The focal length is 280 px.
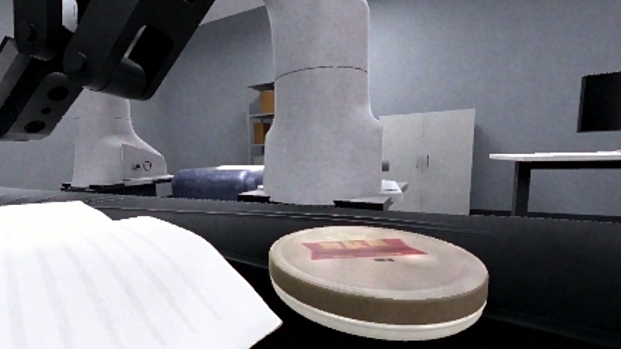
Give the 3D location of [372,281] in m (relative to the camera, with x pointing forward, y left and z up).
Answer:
(0.089, -0.017, -0.034)

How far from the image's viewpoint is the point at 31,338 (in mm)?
49

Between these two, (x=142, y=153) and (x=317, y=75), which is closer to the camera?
(x=317, y=75)

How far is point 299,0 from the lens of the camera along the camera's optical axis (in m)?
0.29

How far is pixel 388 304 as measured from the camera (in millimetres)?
79

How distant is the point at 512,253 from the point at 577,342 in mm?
80

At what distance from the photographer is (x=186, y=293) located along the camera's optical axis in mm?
73

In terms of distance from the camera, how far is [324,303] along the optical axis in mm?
83

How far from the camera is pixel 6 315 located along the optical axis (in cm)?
5.2

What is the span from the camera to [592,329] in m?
0.10

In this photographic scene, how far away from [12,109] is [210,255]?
0.08 meters

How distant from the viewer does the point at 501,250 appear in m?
0.17

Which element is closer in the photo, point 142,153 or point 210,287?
point 210,287

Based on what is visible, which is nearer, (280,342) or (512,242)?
(280,342)

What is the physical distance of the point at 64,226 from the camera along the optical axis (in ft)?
0.51

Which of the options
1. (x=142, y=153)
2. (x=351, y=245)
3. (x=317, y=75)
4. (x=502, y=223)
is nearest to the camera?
(x=351, y=245)

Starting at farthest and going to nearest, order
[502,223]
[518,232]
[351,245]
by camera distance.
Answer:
[502,223] → [518,232] → [351,245]

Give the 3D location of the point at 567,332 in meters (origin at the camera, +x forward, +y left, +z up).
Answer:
(0.094, -0.072, -0.047)

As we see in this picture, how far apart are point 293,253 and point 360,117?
225mm

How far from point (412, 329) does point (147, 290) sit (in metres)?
0.07

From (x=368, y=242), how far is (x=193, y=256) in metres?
0.08

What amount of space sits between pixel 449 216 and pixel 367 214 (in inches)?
2.46

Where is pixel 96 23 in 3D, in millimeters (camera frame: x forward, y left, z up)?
(64, 55, 38)
